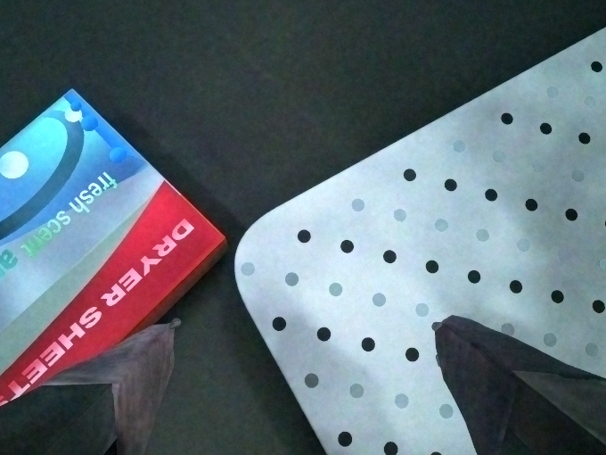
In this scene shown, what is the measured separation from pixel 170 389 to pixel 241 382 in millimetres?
28

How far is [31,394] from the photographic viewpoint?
7.0cm

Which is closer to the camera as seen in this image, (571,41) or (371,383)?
(371,383)

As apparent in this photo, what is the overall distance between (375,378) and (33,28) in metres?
0.202

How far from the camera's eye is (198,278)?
190 mm

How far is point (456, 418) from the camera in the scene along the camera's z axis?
0.546ft

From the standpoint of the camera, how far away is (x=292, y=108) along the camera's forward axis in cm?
21.3

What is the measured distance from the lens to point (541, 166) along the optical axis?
18.8 cm

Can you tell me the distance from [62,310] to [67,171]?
0.158ft

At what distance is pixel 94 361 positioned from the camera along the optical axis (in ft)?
0.267

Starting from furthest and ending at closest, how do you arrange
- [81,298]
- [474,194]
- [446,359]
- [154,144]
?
[154,144] > [474,194] > [81,298] > [446,359]

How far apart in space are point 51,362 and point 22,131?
8.1cm

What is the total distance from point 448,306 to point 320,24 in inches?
5.41

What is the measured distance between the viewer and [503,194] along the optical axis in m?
0.184

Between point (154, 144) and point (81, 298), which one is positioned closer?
point (81, 298)

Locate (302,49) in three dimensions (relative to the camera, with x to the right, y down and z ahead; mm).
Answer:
(0, -80, 219)

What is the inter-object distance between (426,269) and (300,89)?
97 millimetres

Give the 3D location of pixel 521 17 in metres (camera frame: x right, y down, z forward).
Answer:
(0.104, -0.100, 0.234)

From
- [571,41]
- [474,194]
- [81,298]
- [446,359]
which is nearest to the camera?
[446,359]

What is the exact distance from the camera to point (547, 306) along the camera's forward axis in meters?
0.178

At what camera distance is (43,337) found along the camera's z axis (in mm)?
157

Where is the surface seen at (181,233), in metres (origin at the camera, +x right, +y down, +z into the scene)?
(-0.043, 0.002, 0.168)

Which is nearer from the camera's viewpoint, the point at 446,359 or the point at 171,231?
the point at 446,359
